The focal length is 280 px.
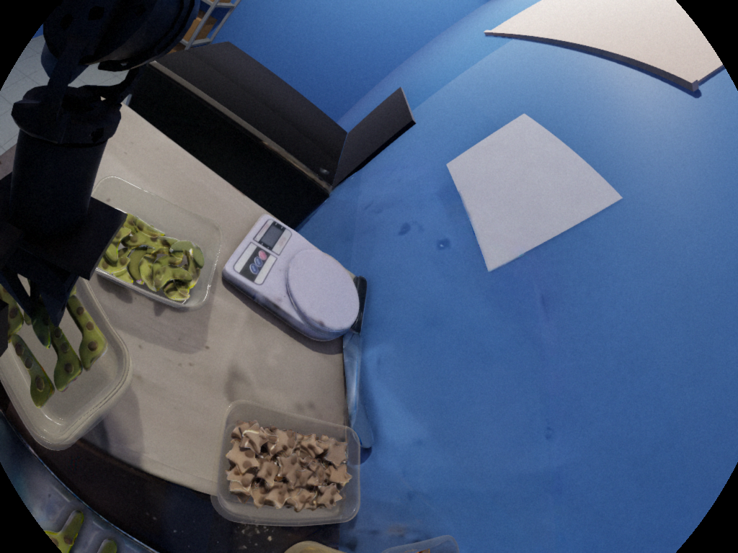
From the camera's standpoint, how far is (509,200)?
397 mm

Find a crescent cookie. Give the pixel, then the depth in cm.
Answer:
(184, 244), 30.6 cm

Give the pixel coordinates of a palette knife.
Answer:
(359, 422)

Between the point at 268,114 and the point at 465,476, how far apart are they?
1.296 m

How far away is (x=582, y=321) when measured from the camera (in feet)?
0.773

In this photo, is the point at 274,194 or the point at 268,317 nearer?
the point at 268,317

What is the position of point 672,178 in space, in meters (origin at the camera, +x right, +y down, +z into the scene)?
(0.373, -0.121, 0.189)

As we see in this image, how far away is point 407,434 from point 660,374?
298 mm

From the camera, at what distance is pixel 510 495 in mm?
194

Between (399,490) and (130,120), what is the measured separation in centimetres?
69.3

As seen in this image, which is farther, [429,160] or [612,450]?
[429,160]

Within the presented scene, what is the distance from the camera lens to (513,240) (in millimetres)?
357

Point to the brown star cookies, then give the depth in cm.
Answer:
(279, 495), 24.1 cm

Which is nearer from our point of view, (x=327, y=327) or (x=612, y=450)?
(x=612, y=450)

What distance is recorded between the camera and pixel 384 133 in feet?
3.264

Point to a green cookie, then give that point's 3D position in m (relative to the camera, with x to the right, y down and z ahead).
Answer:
[91,335], at (-0.254, 0.054, 0.168)

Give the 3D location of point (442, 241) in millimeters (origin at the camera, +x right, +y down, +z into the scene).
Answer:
(125, -60, 472)

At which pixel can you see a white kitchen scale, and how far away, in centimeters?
(287, 289), 40.4 centimeters

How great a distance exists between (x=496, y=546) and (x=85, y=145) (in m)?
0.422

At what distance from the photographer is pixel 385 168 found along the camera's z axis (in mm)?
835

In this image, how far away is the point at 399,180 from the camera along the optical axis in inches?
28.34

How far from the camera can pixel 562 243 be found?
11.64 inches
